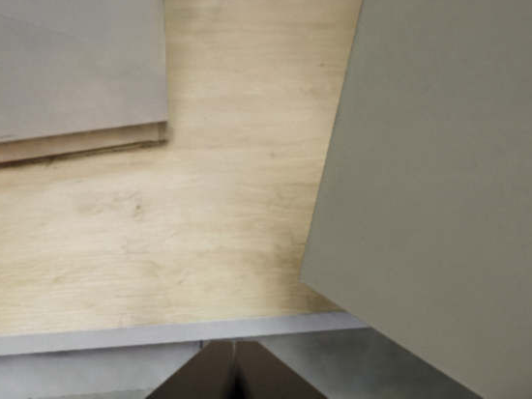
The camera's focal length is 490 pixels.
Is the separation between the spot at pixel (374,178) and the tool tip below 6cm?
Answer: No
how much up/down does the arm need to go, in the gripper frame, to face the spot at pixel (139,25) straight on
Answer: Up 12.0cm
Relative to my fingertips, how far to the side is the spot at pixel (485,265)?
Answer: Right 9.7cm
What is the projected distance from the fingertips to the spot at pixel (485,265) along the approach direction?
Answer: 9.8cm
How far does the hand have to reach forward to get level with the spot at pixel (139,25)?
Answer: 35.7cm
Gripper needs to go left or right to reach the spot at pixel (139,25)?
Answer: Left
